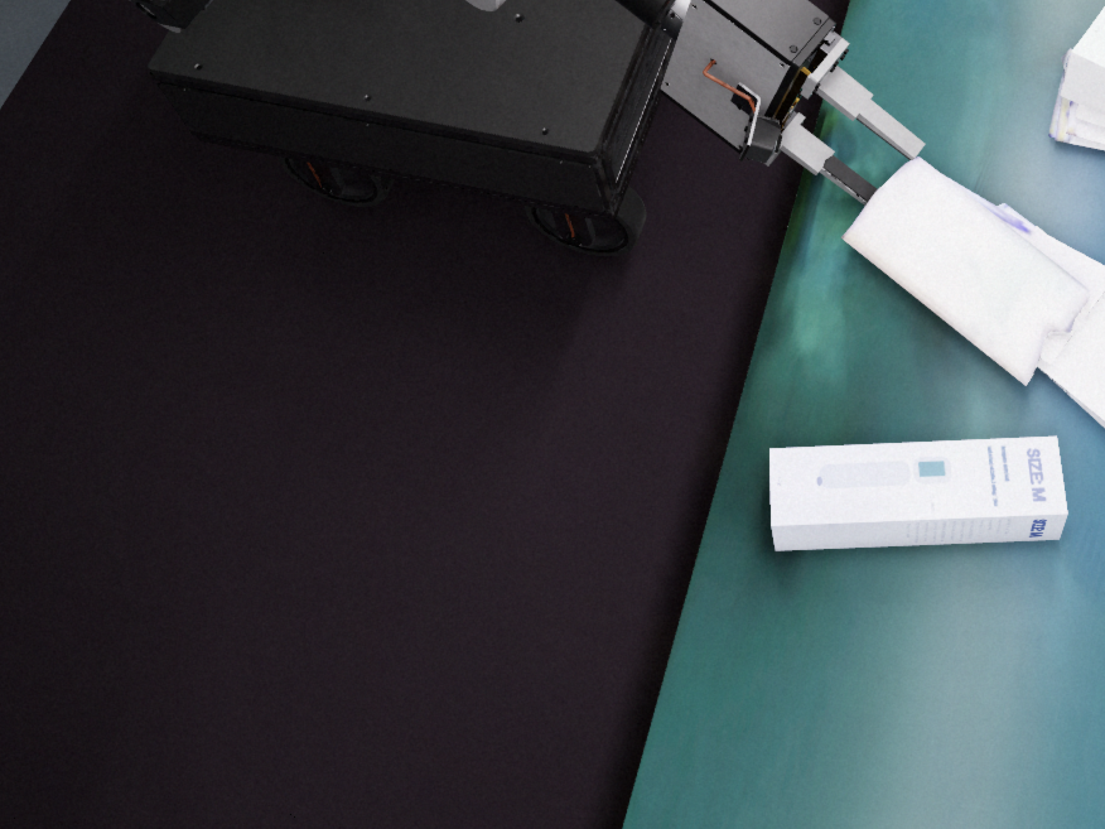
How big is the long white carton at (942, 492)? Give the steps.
Real size ≈ 17.4 cm
Endpoints: (770, 500), (1064, 487)
Size in pixels = √((1064 - 770)² + (500 - 487)²) = 294 px
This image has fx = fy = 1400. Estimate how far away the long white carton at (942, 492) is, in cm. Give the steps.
Depth = focal length × real size / size in pixels = 1400 × 17.4 / 294 = 82.9 cm
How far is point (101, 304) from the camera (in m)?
1.870
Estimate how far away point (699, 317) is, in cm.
179.8
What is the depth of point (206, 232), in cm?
192.0
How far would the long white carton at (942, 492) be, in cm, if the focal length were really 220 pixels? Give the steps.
Depth = focal length × real size / size in pixels = 220 × 17.4 / 294 = 13.0 cm
